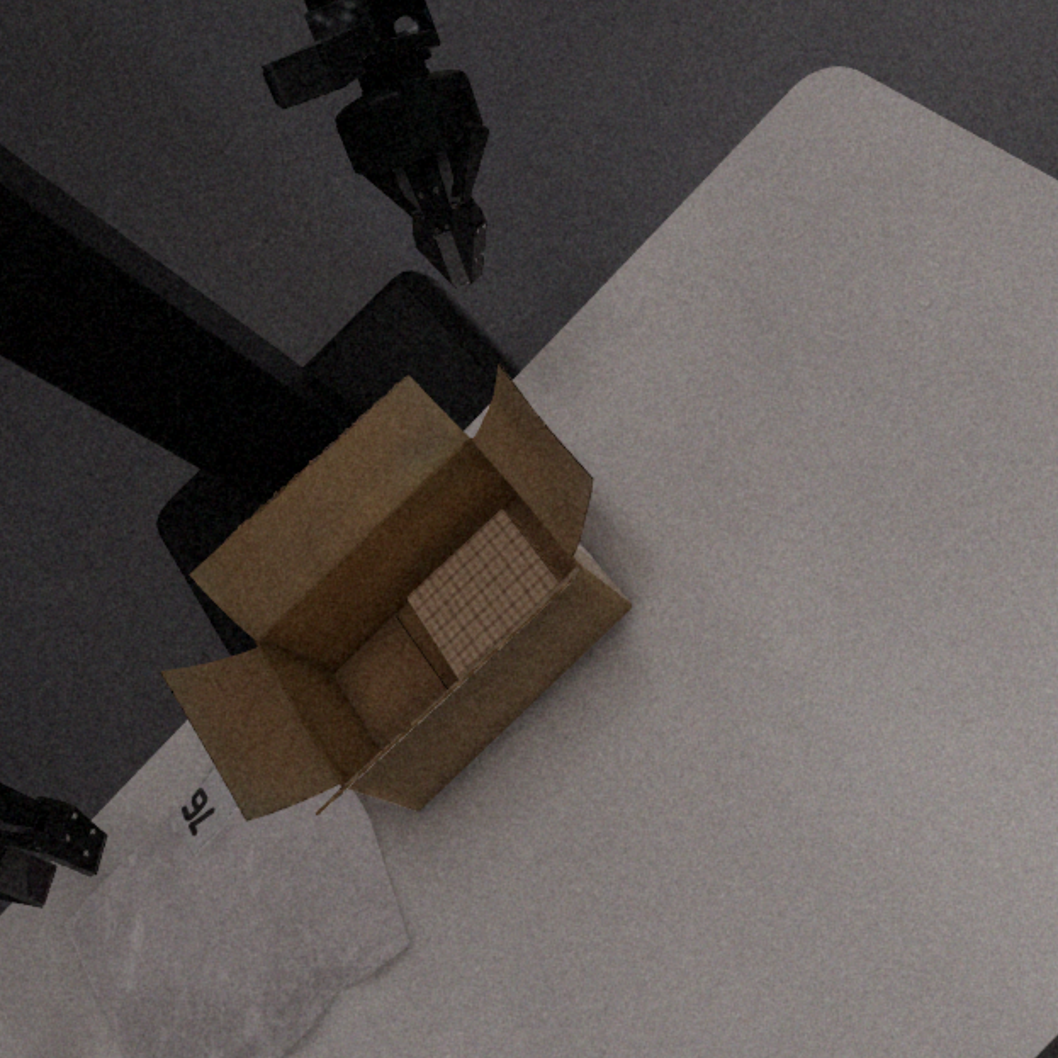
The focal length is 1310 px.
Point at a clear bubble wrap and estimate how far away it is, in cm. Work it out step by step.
Location: (177, 975)
Edge pixels: (115, 1037), (363, 806)
Size in pixels = √((363 - 115)² + (1037 - 806)²) = 339 px
True size ≈ 26.1 cm
Distance from the camera = focal length × true size / size in pixels = 1310 × 26.1 / 339 = 100.9 cm
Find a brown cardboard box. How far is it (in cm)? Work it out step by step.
Location: (386, 530)
Edge pixels: (218, 770), (567, 449)
Size in pixels = √((567 - 218)² + (770 - 449)²) = 474 px
True size ≈ 31.7 cm
Distance from the camera = focal length × true size / size in pixels = 1310 × 31.7 / 474 = 87.6 cm
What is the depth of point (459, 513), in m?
1.007
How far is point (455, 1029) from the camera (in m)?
0.887
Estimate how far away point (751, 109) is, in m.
2.113
